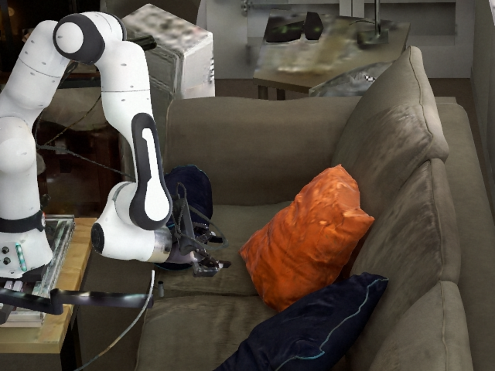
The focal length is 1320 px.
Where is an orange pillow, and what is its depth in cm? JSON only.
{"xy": [287, 271], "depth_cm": 357.0}
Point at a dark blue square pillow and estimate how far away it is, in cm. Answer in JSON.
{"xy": [319, 348], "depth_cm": 292.5}
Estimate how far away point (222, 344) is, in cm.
349.2
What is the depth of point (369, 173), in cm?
367.2
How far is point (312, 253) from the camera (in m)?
3.532
